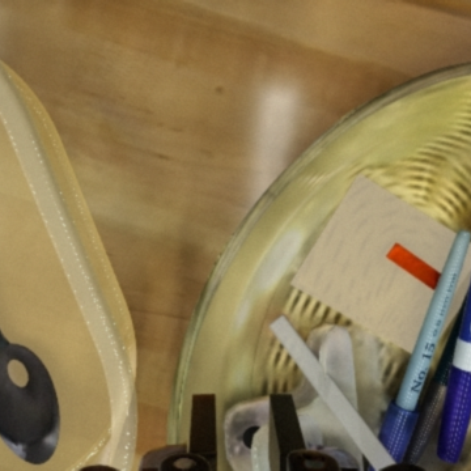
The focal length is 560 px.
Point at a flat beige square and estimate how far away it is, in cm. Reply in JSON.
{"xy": [370, 264], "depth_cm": 25.1}
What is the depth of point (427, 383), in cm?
26.3
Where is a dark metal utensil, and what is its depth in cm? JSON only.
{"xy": [34, 412], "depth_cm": 26.6}
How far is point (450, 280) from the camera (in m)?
0.245
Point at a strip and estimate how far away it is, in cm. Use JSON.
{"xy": [353, 418], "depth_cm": 23.6}
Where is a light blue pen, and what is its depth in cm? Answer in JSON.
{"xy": [389, 433], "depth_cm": 25.2}
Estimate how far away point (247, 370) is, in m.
0.259
